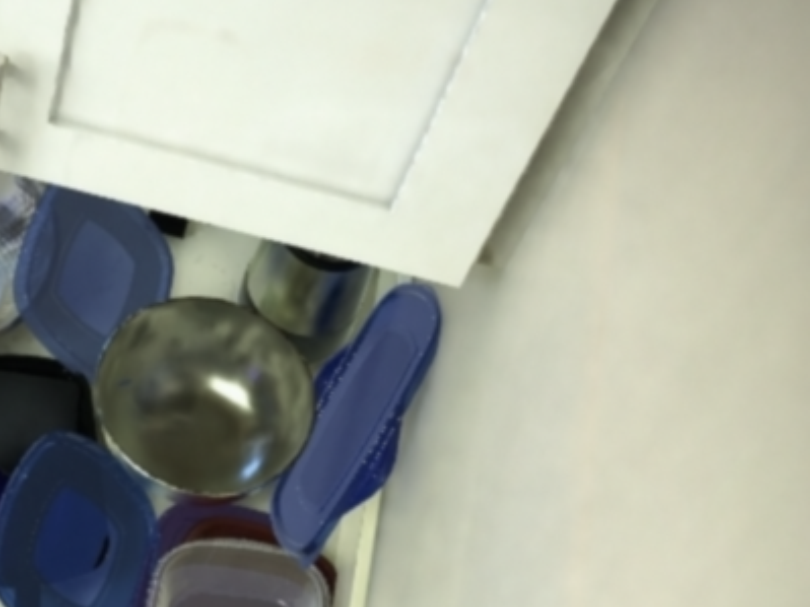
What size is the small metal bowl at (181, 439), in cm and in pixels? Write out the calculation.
Real size ≈ 19.2 cm
Opposite edges: (103, 433), (306, 365)
Size in the image = √((306 - 103)² + (433 - 365)²) = 214 px
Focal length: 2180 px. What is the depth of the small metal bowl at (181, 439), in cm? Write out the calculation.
Depth = focal length × real size / size in the image = 2180 × 19.2 / 214 = 195.6 cm
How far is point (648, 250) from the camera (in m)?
1.180
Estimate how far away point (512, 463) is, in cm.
139.2
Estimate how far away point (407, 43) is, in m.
1.345
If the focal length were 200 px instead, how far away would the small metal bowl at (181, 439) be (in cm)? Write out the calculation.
Depth = focal length × real size / size in the image = 200 × 19.2 / 214 = 17.9 cm
